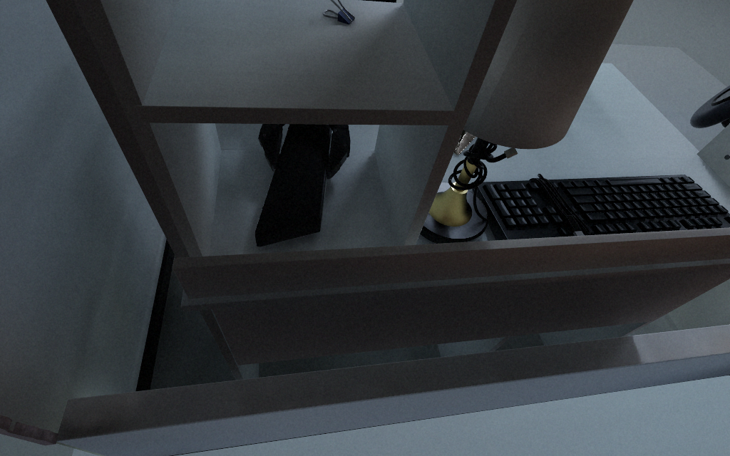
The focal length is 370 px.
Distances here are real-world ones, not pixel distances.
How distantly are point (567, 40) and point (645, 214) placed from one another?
0.449 metres

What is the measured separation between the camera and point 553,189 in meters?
0.627

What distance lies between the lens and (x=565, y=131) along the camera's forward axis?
0.404 m

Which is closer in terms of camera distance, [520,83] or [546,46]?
[546,46]

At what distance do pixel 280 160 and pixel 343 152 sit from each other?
3.67 inches

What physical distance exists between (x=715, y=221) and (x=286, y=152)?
716 mm

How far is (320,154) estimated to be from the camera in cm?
57.0

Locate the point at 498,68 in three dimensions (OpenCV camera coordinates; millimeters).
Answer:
(125, -149, 349)

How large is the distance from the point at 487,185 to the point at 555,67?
303mm

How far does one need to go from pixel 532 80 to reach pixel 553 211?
315 millimetres

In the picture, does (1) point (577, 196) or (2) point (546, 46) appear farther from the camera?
(1) point (577, 196)

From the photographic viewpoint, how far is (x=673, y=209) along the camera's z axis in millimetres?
636

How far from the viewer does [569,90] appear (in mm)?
353

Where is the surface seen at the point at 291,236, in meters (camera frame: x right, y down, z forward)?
(-0.098, 0.011, 0.500)

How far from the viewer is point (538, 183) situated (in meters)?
0.644

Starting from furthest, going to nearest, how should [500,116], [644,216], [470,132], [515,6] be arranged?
1. [644,216]
2. [470,132]
3. [500,116]
4. [515,6]

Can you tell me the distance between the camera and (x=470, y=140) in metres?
0.728

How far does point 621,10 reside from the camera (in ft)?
1.017

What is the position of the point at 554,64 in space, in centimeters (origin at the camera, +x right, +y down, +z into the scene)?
(16.8, -14.5, 33.1)

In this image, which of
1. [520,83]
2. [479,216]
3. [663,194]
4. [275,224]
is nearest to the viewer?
[520,83]

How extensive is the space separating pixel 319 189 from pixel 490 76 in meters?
0.266

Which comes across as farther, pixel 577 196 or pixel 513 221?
pixel 577 196

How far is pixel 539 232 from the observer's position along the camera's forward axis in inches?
22.49
